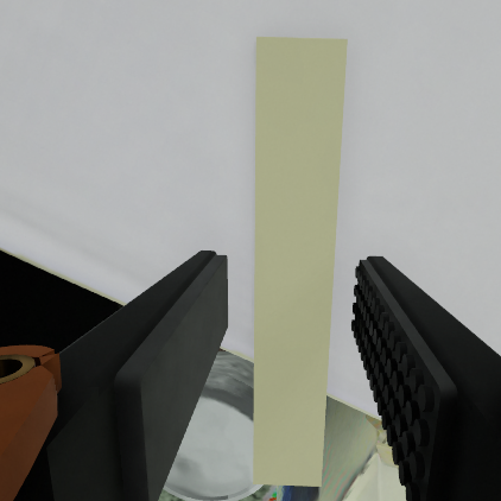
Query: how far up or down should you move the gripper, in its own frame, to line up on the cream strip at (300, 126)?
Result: 1.7 in up
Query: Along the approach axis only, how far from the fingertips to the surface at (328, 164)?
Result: 0.8 in
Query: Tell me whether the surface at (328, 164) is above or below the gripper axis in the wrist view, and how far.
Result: 1.3 in up
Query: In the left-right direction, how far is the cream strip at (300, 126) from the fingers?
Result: 0.1 in right
